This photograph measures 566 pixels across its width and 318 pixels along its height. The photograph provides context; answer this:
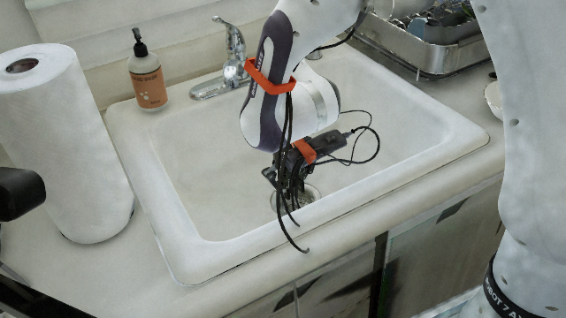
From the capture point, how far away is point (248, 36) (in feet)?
3.65

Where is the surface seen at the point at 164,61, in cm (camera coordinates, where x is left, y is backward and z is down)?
(27.7, -104.0, -22.9)

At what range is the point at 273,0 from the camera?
1.12 m

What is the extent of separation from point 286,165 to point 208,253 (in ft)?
0.81

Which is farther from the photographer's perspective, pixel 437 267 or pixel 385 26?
pixel 385 26

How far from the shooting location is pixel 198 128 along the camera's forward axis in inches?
39.88

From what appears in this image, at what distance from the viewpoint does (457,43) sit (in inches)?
34.99

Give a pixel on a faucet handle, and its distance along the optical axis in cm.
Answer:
(240, 45), 97.4 cm

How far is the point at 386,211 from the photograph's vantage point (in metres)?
0.72

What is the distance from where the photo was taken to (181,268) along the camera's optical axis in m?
0.65

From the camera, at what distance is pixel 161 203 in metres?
0.75

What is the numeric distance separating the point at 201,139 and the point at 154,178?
0.25m

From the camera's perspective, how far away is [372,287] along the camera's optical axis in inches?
33.62

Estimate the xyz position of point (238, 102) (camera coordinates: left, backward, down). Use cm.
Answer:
(10.4, -102.9, -13.0)

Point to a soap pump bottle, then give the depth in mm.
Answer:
[144, 83], 920 mm

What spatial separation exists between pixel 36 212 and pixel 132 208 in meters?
0.18

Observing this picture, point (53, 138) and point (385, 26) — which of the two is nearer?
point (53, 138)

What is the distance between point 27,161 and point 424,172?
61.9 centimetres

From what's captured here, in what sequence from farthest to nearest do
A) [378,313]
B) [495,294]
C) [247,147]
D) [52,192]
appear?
[247,147]
[378,313]
[52,192]
[495,294]
